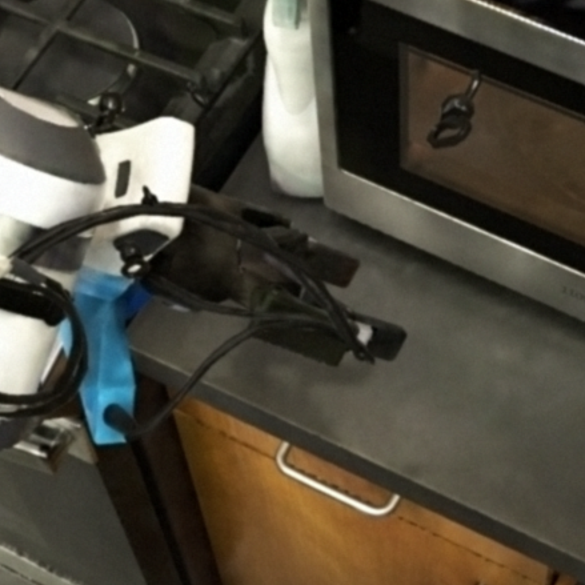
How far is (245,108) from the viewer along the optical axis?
4.155 feet

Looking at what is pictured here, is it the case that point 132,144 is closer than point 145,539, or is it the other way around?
point 132,144

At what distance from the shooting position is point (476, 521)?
44.05 inches

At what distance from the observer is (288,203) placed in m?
1.246

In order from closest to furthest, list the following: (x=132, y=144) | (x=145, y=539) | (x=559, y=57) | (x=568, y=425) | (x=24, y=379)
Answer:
(x=24, y=379)
(x=132, y=144)
(x=559, y=57)
(x=568, y=425)
(x=145, y=539)

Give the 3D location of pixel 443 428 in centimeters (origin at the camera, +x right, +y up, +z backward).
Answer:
(10.7, -9.7, -113.6)

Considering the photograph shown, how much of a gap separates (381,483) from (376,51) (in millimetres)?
317

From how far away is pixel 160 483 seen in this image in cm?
143.6

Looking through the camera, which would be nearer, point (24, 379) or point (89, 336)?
point (24, 379)

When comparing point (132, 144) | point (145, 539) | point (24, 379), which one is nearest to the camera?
point (24, 379)

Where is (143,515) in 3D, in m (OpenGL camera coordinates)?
(-0.133, -0.199, -1.429)

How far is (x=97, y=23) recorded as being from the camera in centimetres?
126.4

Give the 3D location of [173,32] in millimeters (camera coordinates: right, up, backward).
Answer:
(-96, 210, -1304)

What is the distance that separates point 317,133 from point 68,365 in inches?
23.76

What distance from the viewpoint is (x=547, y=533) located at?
108.9 cm

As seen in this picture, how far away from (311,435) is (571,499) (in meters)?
0.189

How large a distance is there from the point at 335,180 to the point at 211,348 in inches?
6.04

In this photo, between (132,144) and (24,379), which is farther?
(132,144)

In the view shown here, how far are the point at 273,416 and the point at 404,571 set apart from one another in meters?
0.284

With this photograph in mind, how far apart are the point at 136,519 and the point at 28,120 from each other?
706 mm

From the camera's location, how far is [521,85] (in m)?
0.975

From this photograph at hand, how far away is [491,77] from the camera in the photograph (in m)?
0.985

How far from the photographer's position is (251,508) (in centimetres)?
144.0
